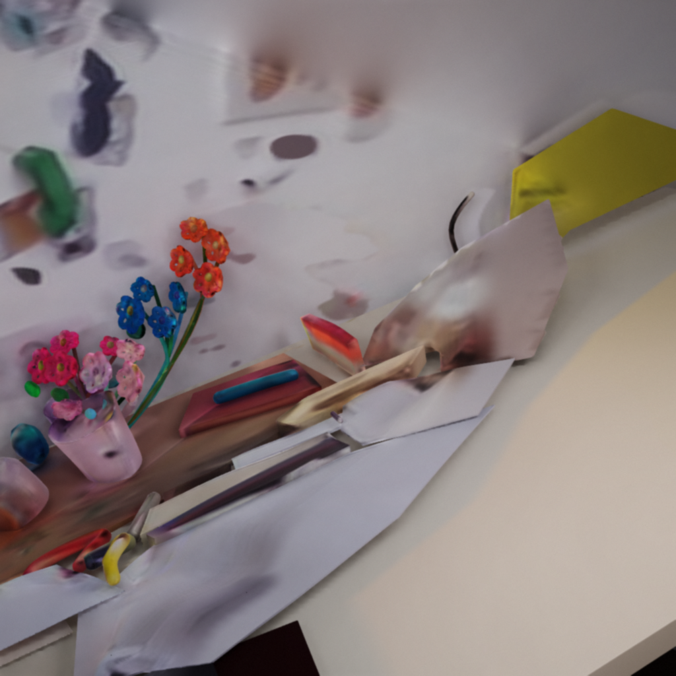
<question>Roughly how far is the surface at (305, 435) from the pale grey sheet at pixel (174, 581) in the actual scene?
(1) 0.2 m
(2) 0.3 m</question>
<answer>(2) 0.3 m</answer>
<question>Roughly how far is the dark thin strip at pixel (206, 501) from the surface at (517, 350) in the actual scene? Roughly is fine.</question>
<answer>0.4 m</answer>
<question>Roughly how far is the surface at (471, 425) from the surface at (59, 533) in the actual scene?
(1) 0.4 m
(2) 0.3 m
(3) 0.1 m
(4) 0.2 m</question>
<answer>(1) 0.4 m</answer>
<question>Roughly how far is the surface at (515, 320) from the white sheet at pixel (403, 405) in the actual scene? Roughly is fine.</question>
<answer>0.2 m</answer>
